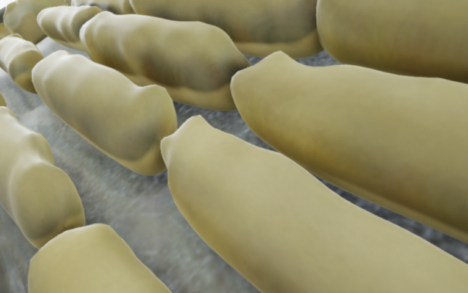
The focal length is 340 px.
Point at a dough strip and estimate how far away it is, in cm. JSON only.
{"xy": [149, 116], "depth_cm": 12.4}
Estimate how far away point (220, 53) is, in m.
0.135
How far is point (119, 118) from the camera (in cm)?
13.1
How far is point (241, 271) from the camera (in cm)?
8.1
